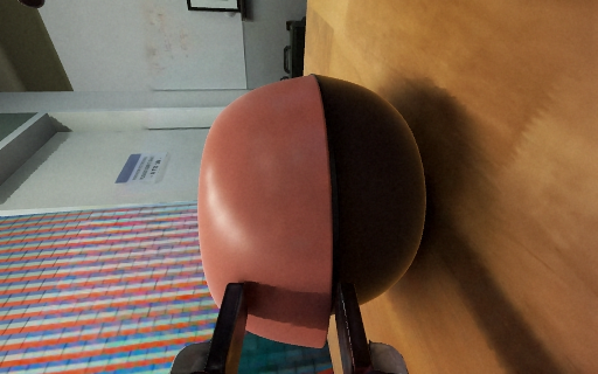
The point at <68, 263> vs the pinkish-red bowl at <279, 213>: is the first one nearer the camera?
No
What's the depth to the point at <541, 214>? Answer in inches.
I'd estimate 4.3 in.
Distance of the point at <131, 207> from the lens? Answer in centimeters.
The camera is 112.5 cm from the point at <131, 207>.
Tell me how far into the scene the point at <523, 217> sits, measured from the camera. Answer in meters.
0.115 m from the camera.
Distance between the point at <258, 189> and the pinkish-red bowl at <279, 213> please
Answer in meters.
approx 0.013 m
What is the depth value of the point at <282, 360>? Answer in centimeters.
Approximately 70.2 cm.
